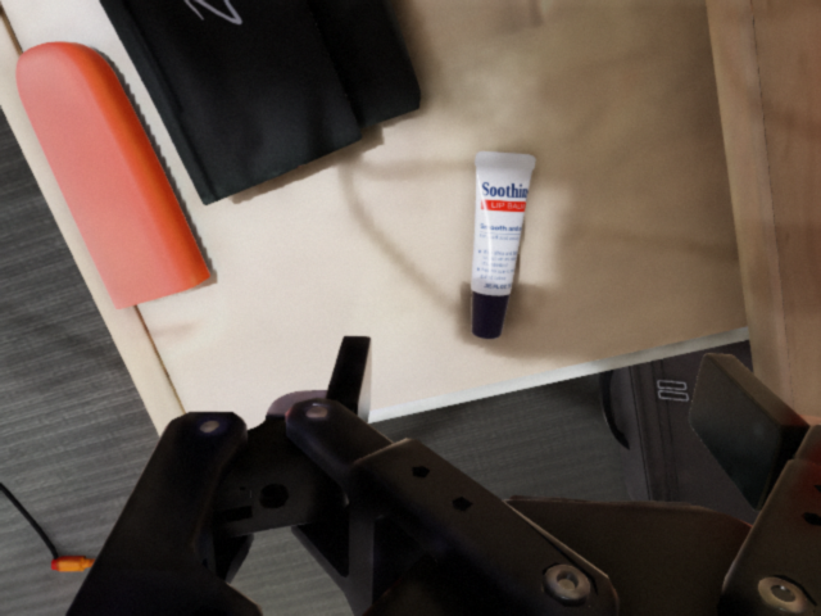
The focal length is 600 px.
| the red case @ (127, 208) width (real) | 4.3 cm |
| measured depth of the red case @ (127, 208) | 26.1 cm |
